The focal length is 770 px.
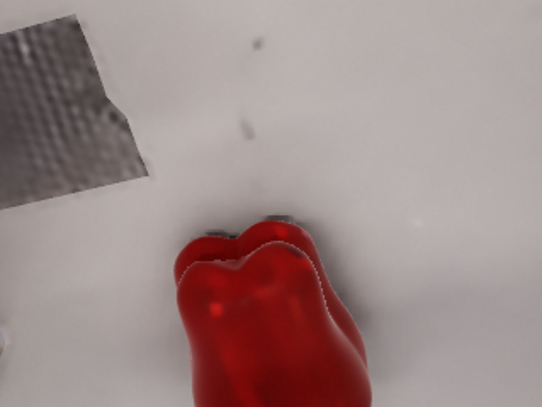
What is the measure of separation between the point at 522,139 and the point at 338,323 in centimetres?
7.3

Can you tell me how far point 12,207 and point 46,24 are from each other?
5.7 centimetres

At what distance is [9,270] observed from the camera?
0.755ft

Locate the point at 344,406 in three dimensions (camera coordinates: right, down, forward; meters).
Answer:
(0.019, 0.053, 0.212)

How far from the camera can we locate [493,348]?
25.5cm

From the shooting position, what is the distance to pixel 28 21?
7.60 inches

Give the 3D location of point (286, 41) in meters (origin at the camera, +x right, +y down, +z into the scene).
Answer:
(0.004, -0.043, 0.201)

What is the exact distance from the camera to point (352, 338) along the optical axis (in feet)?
0.755

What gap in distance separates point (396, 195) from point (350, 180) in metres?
0.014

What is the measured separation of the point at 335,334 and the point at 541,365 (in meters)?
0.083

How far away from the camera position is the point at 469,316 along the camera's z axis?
0.248m

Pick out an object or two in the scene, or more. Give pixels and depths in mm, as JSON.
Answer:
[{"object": "red bell pepper", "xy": [252, 353], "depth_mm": 204}]

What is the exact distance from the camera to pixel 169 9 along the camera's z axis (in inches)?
7.65

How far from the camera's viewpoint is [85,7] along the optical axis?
19.2 centimetres

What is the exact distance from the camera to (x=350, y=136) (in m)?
0.215
